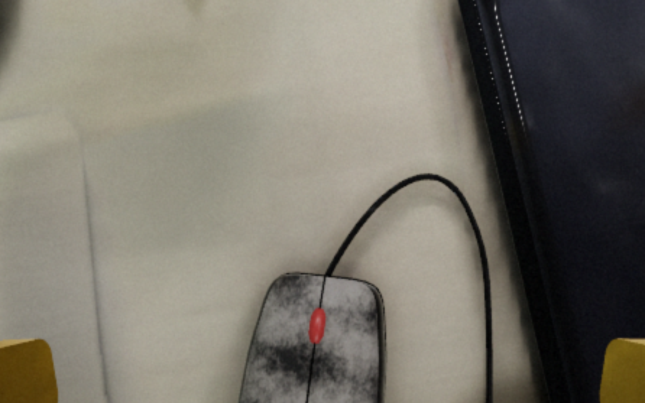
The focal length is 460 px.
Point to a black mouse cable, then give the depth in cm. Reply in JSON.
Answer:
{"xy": [423, 175], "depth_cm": 20.3}

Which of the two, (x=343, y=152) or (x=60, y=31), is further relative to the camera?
(x=60, y=31)

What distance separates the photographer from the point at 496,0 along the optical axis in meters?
0.22

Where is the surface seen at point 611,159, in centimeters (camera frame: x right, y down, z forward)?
(12.8, -1.9, 20.3)

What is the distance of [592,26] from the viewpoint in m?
0.21

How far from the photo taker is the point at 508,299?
0.20 m

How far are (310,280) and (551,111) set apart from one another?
0.13 m

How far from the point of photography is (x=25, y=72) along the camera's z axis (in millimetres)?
240

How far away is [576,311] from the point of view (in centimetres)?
19.4

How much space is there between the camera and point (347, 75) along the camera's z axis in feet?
0.73

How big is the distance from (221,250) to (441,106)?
0.12 m

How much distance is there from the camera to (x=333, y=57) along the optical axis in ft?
0.74

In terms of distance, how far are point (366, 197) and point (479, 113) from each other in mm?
66

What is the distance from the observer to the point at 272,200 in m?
0.22

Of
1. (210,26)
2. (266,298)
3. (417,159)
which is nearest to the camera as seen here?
(266,298)

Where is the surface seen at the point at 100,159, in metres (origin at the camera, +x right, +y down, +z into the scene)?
(-0.110, -0.021, 0.228)

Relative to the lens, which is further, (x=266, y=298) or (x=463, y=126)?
(x=463, y=126)
